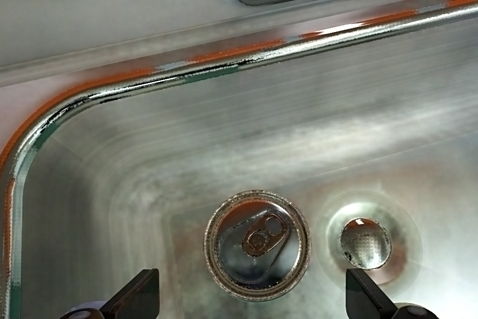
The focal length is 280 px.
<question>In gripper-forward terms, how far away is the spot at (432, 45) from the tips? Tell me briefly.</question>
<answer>The spot at (432, 45): 6.9 cm.</answer>
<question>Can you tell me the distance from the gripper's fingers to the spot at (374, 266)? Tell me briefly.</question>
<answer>Looks like 14.4 cm.</answer>
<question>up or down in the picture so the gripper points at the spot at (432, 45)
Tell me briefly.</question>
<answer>Shift up.</answer>
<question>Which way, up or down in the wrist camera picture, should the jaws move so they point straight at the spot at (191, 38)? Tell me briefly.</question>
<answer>Up in the wrist-cam view.</answer>
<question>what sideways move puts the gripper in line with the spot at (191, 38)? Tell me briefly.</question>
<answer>3.8 cm to the left.</answer>
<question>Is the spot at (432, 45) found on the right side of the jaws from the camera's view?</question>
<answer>yes</answer>
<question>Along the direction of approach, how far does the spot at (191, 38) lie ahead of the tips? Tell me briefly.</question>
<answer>Around 3.6 cm to go.</answer>
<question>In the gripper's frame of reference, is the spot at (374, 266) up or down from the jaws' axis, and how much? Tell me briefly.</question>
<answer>You'd move 3.3 cm down.</answer>
